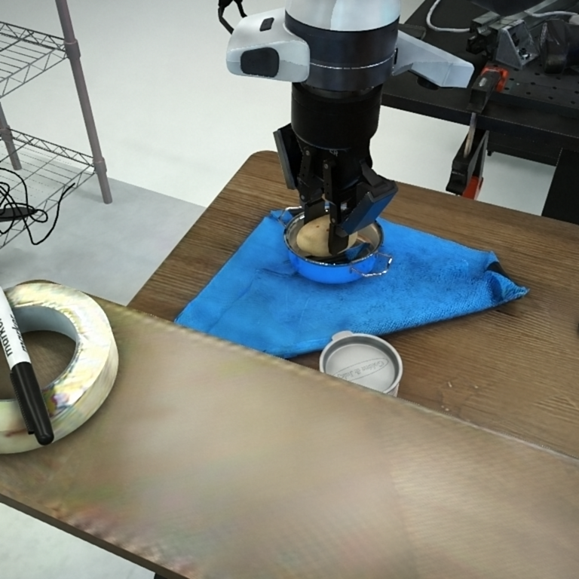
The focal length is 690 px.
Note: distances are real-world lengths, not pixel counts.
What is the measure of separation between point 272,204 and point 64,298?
1.180 ft

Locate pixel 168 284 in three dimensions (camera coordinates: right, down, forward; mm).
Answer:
(-120, -5, 686)

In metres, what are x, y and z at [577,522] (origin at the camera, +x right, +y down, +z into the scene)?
(0.156, 0.126, 0.374)

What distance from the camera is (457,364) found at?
614mm

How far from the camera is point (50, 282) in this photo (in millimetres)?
504

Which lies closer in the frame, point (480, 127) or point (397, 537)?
point (397, 537)

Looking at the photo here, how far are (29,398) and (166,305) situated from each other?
0.282 metres

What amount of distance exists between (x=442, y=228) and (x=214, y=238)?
0.808 feet

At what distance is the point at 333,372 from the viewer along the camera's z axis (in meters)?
0.547

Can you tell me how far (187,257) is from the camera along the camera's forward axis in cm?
71.4

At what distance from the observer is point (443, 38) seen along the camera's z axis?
0.928m

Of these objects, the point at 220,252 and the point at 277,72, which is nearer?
the point at 277,72

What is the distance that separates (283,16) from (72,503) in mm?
387

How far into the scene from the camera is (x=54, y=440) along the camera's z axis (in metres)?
0.409

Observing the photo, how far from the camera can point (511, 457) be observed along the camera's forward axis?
402 mm

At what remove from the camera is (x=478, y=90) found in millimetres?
741

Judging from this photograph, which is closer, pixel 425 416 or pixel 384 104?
pixel 425 416
